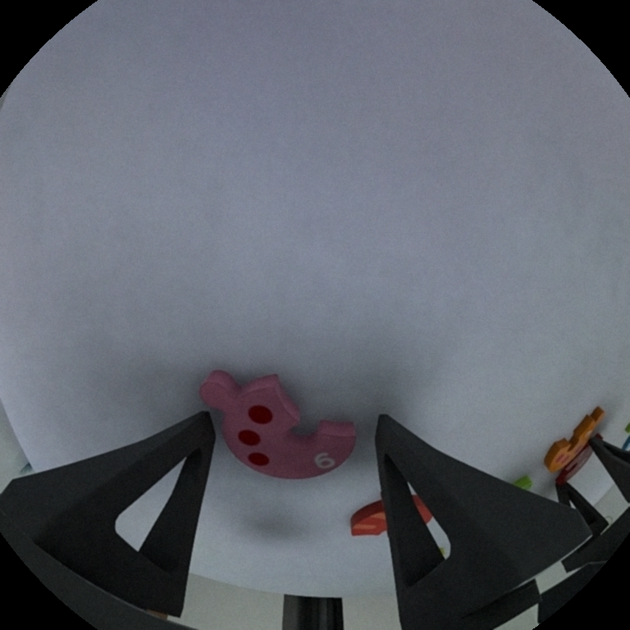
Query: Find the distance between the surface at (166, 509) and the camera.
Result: approximately 61 mm
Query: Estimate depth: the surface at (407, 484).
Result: approximately 71 mm
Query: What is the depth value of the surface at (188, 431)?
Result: approximately 71 mm
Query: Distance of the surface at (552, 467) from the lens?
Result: approximately 110 mm
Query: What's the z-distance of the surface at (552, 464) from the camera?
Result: approximately 108 mm
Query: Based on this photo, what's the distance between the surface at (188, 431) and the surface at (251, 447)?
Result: approximately 27 mm
